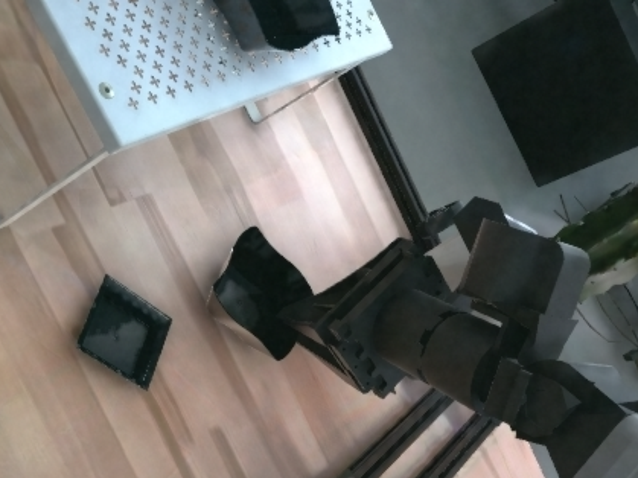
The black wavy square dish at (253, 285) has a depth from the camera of 72.5cm.
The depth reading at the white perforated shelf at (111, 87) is 46.4cm.
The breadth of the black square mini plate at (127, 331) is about 6.2cm.
